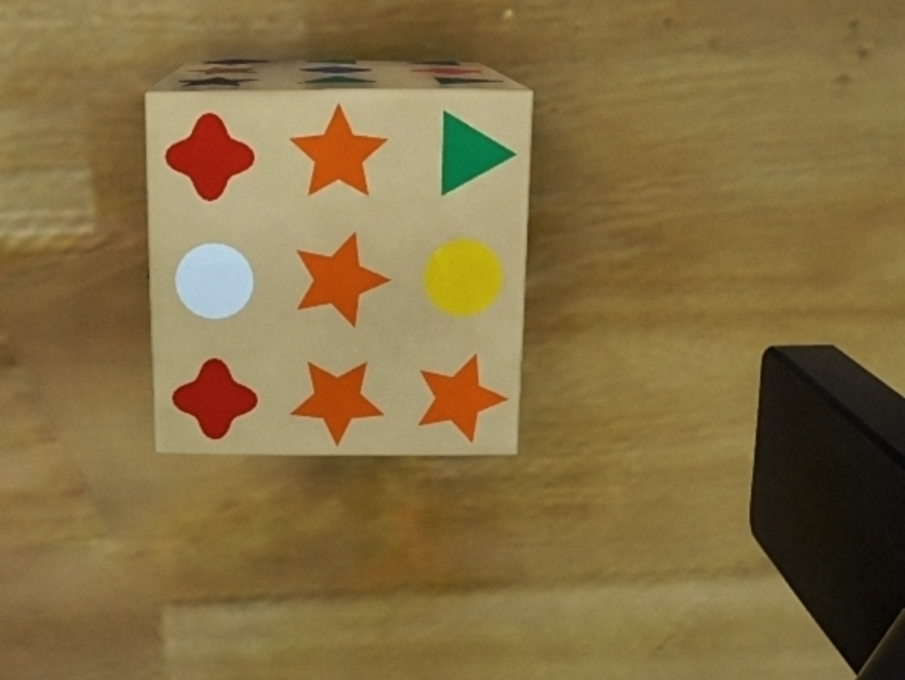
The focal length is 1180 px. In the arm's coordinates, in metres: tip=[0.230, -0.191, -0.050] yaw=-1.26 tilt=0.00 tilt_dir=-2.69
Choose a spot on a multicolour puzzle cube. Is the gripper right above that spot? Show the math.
Multicolour puzzle cube: pixel (268, 301)
Going straight down, the gripper lands at: (341, 302)
Error right in the image ≈ -0.011 m
Error up in the image ≈ 0.001 m
Image right, in the arm's axes = (cos(yaw), sin(yaw)) = (cos(-1.26), sin(-1.26)) = (0.306, -0.952)
Image up, in the arm's axes = (-sin(yaw), cos(yaw)) = (0.952, 0.306)
Move = error right × image right + error up × image up = -0.011 × (0.306, -0.952) + 0.001 × (0.952, 0.306) = (-0.002, 0.011) m
Goal = tip + move = (0.230, -0.191) + (-0.002, 0.011) = (0.228, -0.180) m
Length of the move = √((-0.002)² + 0.011²) = 0.011 m
Lined up (within 0.02 m)? 0.011 < 0.02, so yes
